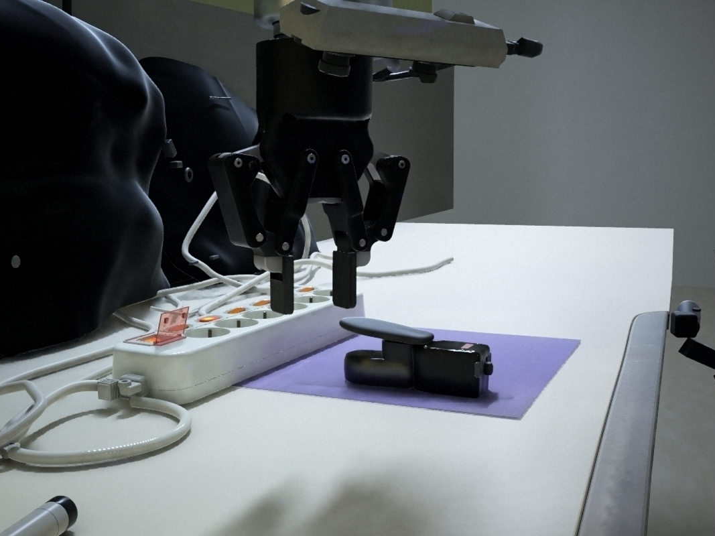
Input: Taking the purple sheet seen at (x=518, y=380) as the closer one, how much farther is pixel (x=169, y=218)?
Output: 46.3 cm.
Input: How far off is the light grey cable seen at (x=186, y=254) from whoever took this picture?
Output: 114.9 cm.
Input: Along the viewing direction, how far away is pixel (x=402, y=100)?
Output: 204.2 cm.
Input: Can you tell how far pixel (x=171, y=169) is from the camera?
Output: 121.6 cm.
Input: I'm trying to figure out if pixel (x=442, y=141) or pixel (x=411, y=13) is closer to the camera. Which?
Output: Pixel (x=411, y=13).
